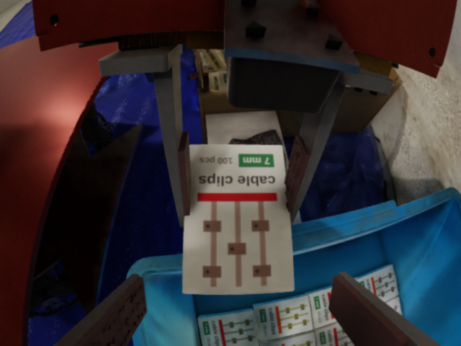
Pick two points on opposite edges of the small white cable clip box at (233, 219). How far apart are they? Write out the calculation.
Actual size ≈ 6.1 cm
Endpoints: (184, 219), (290, 219)
Size in pixels = 290 - 184 = 106 px
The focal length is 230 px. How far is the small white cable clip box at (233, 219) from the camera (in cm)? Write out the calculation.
Depth = focal length × actual size / size in pixels = 230 × 6.1 / 106 = 13.2 cm
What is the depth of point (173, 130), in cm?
9.5
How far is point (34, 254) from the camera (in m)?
0.148
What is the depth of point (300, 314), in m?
0.336
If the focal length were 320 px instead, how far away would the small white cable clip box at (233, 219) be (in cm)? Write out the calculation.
Depth = focal length × actual size / size in pixels = 320 × 6.1 / 106 = 18.4 cm
